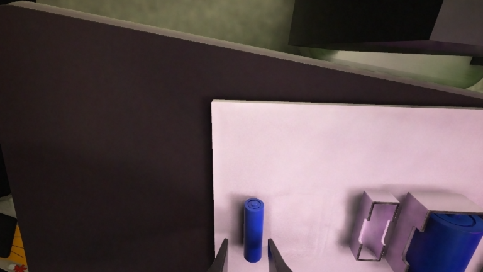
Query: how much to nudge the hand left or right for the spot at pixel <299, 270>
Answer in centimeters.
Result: 4.5 centimeters to the right
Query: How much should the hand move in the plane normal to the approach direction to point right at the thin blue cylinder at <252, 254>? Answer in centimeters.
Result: 0.4 centimeters to the right, then 1.1 centimeters down
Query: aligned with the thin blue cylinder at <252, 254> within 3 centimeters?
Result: yes
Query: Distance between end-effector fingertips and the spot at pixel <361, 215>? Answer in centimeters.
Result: 8.7 centimeters
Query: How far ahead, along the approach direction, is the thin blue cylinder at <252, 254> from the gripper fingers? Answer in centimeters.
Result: 0.5 centimeters
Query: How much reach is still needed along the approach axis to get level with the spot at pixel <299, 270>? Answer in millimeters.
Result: 27 millimeters
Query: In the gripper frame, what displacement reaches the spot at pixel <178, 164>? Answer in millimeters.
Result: 52 millimeters to the left, then 58 millimeters up, then 11 millimeters forward
